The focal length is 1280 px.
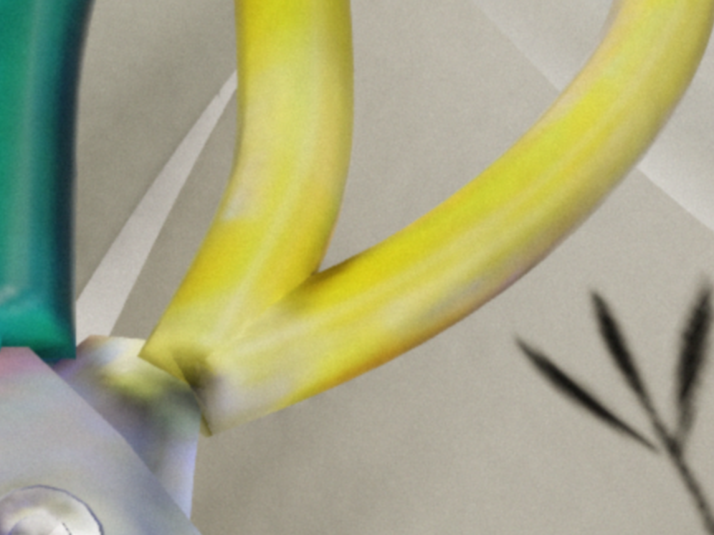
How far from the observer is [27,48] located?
0.408ft

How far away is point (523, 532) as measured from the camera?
24.1 cm

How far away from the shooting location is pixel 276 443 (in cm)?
23.7

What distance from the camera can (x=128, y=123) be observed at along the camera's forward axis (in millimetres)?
234

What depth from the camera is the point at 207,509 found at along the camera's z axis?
0.23 m

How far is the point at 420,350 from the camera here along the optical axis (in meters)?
0.25

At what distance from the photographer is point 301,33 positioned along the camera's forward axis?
0.438ft

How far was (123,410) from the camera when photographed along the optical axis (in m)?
0.12
